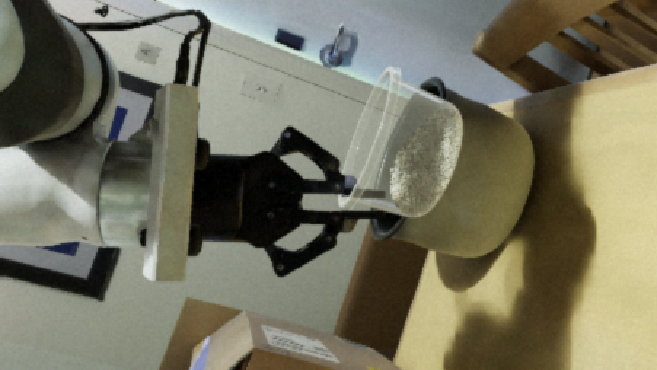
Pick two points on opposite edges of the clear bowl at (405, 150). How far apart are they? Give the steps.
Physical size ≈ 11.3 cm
Edges: (384, 211), (424, 90)
Size in pixels = √((424 − 384)² + (211 − 90)²) = 127 px
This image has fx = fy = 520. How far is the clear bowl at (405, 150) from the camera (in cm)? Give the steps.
Depth = focal length × physical size / size in pixels = 520 × 11.3 / 127 = 46.3 cm
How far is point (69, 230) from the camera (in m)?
0.394
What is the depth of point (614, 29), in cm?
198.9
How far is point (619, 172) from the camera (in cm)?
51.8
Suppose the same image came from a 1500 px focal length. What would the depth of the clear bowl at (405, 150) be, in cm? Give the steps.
Depth = focal length × physical size / size in pixels = 1500 × 11.3 / 127 = 133.5 cm
